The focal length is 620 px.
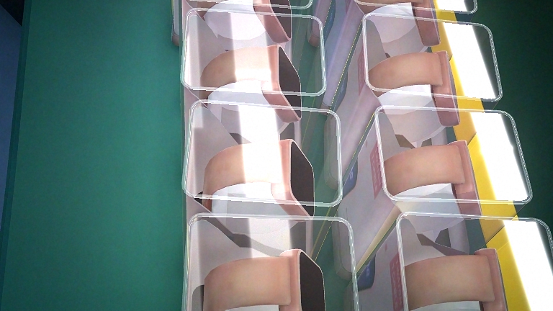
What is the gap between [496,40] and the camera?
1.992 ft

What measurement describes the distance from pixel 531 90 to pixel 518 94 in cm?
1.6

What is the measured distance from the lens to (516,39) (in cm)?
61.1

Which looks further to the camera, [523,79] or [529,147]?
[523,79]

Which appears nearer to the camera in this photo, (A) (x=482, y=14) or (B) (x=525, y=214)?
(B) (x=525, y=214)

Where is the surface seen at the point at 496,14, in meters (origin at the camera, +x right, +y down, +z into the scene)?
(0.220, -0.141, 0.624)

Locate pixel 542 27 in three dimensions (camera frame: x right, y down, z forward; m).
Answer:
(0.266, -0.128, 0.623)

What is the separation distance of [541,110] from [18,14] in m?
1.167

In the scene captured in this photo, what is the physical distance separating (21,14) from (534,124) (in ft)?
3.758

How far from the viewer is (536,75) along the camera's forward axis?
591 mm

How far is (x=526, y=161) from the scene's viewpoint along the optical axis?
0.541 metres

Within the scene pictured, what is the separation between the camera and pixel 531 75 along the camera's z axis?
0.590m

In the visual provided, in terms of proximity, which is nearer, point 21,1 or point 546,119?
point 546,119

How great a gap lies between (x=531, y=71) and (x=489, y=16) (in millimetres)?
72

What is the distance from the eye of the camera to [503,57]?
597 millimetres

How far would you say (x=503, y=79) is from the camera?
22.99 inches

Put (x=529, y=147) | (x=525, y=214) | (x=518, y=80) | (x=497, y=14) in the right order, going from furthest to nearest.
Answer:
1. (x=497, y=14)
2. (x=518, y=80)
3. (x=529, y=147)
4. (x=525, y=214)

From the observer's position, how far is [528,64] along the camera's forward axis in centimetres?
59.7

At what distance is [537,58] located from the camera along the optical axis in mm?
602

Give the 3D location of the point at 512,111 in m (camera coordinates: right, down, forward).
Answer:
(0.214, -0.040, 0.566)

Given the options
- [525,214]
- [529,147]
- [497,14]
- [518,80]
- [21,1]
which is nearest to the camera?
[525,214]

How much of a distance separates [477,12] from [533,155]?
0.164 m

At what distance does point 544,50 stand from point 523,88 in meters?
0.058
